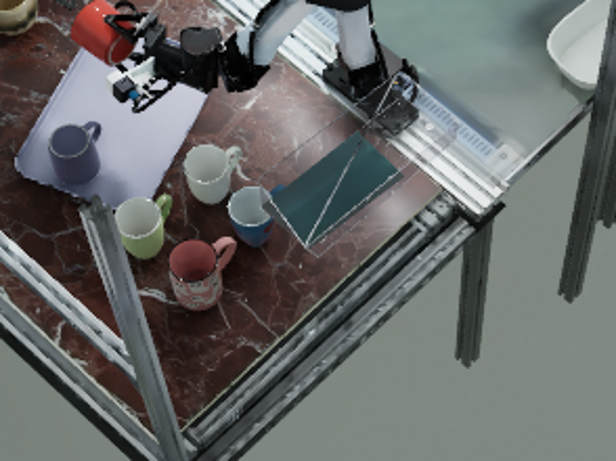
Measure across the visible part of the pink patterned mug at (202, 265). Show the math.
Real span: about 13.0 cm
Endpoints: (202, 239), (202, 310)
Span in pixels = 310 - 239 = 71 px
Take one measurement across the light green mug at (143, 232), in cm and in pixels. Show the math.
Real span: about 11.2 cm
Endpoints: (143, 197), (143, 259)
Span in pixels = 259 - 197 = 62 px
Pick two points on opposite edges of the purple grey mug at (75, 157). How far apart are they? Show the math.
Real span: about 11.5 cm
Endpoints: (75, 123), (75, 185)
Span in pixels = 185 - 123 = 62 px
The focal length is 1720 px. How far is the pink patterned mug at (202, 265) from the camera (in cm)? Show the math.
Depth = focal length * real span / span in pixels = 1720 * 13.0 / 71 = 314.9 cm
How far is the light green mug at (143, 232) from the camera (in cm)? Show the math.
Depth = focal length * real span / span in pixels = 1720 * 11.2 / 62 = 310.7 cm
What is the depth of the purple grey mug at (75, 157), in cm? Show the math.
Depth = focal length * real span / span in pixels = 1720 * 11.5 / 62 = 319.0 cm
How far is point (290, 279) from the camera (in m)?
3.103
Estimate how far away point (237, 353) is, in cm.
303.3
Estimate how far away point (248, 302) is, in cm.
307.8
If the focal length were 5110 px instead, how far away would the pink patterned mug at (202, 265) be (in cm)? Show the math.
Depth = focal length * real span / span in pixels = 5110 * 13.0 / 71 = 935.6 cm
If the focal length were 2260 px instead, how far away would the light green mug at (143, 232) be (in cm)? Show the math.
Depth = focal length * real span / span in pixels = 2260 * 11.2 / 62 = 408.3 cm
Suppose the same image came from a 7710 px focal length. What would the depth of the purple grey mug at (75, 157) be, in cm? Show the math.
Depth = focal length * real span / span in pixels = 7710 * 11.5 / 62 = 1430.1 cm
